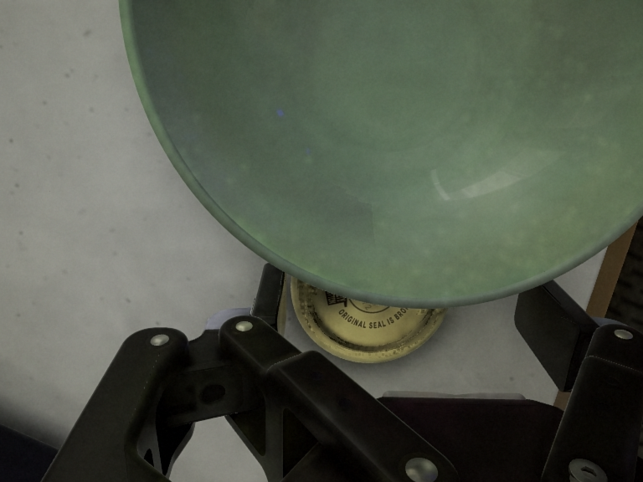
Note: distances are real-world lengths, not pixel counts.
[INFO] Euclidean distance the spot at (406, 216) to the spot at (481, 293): 5.2 cm
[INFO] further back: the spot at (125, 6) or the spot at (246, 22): the spot at (246, 22)
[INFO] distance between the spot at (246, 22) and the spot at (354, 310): 11.5 cm
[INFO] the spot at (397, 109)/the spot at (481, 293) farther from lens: the spot at (397, 109)
